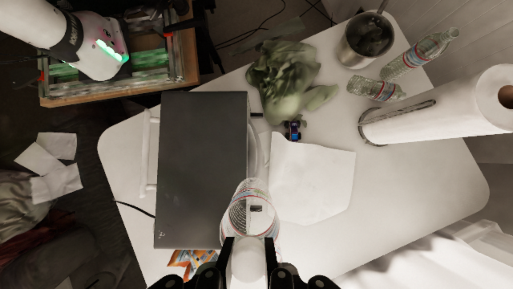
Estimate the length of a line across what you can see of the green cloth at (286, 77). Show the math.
Real span ≈ 22.9 cm
Edge pixels: (259, 93), (315, 61)
Apparent span = √((315 − 259)² + (93 − 61)²) = 64 px
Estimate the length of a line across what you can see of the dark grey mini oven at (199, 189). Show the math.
Real span ≈ 34.7 cm
Edge pixels: (199, 249), (201, 91)
Apparent span = √((201 − 199)² + (249 − 91)²) = 158 px
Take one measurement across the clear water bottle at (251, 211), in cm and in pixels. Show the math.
Real span ≈ 5.1 cm
Edge pixels: (226, 210), (277, 214)
Apparent span = √((277 − 226)² + (214 − 210)²) = 51 px
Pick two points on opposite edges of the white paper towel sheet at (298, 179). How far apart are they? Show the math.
Real span ≈ 28.7 cm
Edge pixels: (269, 172), (350, 192)
Apparent span = √((350 − 269)² + (192 − 172)²) = 83 px
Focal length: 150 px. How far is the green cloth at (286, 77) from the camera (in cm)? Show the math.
Distance = focal length × real span / apparent span = 150 × 22.9 / 64 = 53.7 cm
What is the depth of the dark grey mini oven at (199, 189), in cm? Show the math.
Distance = focal length × real span / apparent span = 150 × 34.7 / 158 = 32.9 cm
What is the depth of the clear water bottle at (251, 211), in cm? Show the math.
Distance = focal length × real span / apparent span = 150 × 5.1 / 51 = 15.0 cm
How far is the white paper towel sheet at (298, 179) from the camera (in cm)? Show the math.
Distance = focal length × real span / apparent span = 150 × 28.7 / 83 = 51.9 cm
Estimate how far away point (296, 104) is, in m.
0.518
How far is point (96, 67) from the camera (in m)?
0.474
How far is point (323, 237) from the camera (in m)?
0.519
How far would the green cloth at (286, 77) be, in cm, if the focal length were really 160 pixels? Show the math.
Distance = focal length × real span / apparent span = 160 × 22.9 / 64 = 57.2 cm
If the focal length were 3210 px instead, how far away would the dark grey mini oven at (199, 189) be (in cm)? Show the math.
Distance = focal length × real span / apparent span = 3210 × 34.7 / 158 = 705.0 cm
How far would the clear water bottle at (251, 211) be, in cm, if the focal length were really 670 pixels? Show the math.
Distance = focal length × real span / apparent span = 670 × 5.1 / 51 = 67.0 cm
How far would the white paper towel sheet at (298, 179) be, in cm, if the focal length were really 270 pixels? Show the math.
Distance = focal length × real span / apparent span = 270 × 28.7 / 83 = 93.4 cm
